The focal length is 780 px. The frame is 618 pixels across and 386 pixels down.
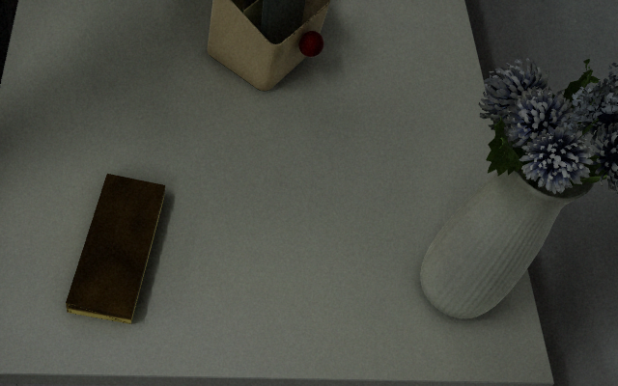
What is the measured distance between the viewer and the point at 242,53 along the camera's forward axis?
944 millimetres

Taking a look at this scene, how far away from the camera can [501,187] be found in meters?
0.70

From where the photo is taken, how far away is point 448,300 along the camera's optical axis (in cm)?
81.7

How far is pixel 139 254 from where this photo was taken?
2.602ft

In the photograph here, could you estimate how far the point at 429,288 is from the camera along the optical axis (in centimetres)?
83.5

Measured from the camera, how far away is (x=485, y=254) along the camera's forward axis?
2.438 ft

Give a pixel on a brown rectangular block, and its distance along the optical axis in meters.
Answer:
(110, 267), 0.779 meters

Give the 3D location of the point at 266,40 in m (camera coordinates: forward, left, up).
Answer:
(0.903, 0.048, 0.176)

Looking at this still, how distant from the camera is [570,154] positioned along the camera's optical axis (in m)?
0.57

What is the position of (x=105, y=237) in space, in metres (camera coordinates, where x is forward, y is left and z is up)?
(0.796, 0.207, -0.046)

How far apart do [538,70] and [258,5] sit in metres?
0.40

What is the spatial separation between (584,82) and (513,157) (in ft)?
0.30

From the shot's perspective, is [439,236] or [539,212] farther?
[439,236]

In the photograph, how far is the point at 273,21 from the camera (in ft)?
2.99

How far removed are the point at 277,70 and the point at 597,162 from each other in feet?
1.46

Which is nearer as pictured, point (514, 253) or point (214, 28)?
point (514, 253)

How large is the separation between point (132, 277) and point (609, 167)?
1.490 ft

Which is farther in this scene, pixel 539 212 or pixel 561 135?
pixel 539 212
